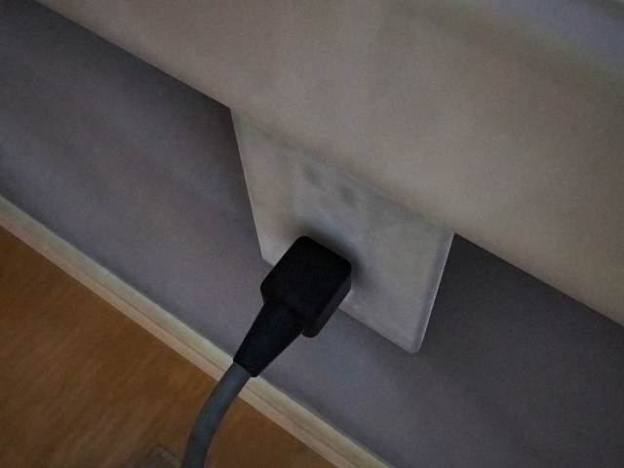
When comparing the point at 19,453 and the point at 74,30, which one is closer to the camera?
the point at 74,30

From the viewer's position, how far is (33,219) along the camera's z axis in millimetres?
608

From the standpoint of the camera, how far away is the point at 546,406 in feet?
0.817

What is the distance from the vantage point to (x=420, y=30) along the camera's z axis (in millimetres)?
119

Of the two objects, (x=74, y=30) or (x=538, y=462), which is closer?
(x=74, y=30)

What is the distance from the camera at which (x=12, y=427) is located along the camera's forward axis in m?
0.581

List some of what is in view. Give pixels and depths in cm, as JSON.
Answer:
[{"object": "power cord", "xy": [213, 406], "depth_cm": 22.5}]

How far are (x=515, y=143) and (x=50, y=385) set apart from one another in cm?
56.3

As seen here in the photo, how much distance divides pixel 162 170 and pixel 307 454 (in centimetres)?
33.6

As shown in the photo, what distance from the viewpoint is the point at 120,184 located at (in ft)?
1.201

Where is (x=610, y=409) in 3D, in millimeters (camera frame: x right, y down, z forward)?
(97, 57, 220)

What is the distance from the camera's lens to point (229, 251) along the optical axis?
0.338 meters

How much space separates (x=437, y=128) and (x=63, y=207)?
41.7 centimetres

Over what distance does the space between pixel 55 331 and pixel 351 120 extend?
54.2 centimetres

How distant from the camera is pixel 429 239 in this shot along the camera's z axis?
19.6 centimetres

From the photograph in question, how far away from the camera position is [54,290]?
0.644 metres

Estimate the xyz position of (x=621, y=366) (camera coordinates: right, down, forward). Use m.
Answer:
(0.090, 0.038, 0.197)

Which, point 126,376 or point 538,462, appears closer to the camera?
point 538,462
